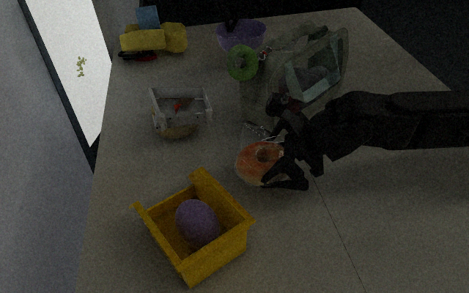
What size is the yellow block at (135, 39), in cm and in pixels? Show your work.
True size ≈ 12.3 cm
Endpoints: (120, 41), (164, 38)
Apparent size = √((164 - 120)² + (41 - 38)²) = 44 px
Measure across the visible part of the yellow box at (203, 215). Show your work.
True size ≈ 12.5 cm
Endpoints: (160, 248), (231, 195)
Apparent size = √((231 - 160)² + (248 - 195)²) = 89 px
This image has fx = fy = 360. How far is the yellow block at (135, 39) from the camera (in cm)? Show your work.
Depth = focal length · true size / apparent size = 360 · 12.3 / 44 = 100.6 cm
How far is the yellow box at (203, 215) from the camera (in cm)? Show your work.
Depth = focal length · true size / apparent size = 360 · 12.5 / 89 = 50.6 cm
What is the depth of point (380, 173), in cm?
65.9
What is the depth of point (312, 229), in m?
0.577
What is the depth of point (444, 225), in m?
0.570
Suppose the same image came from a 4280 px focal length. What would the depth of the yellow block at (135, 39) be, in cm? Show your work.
Depth = focal length · true size / apparent size = 4280 · 12.3 / 44 = 1196.5 cm
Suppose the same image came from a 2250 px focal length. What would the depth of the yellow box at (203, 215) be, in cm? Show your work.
Depth = focal length · true size / apparent size = 2250 · 12.5 / 89 = 316.0 cm
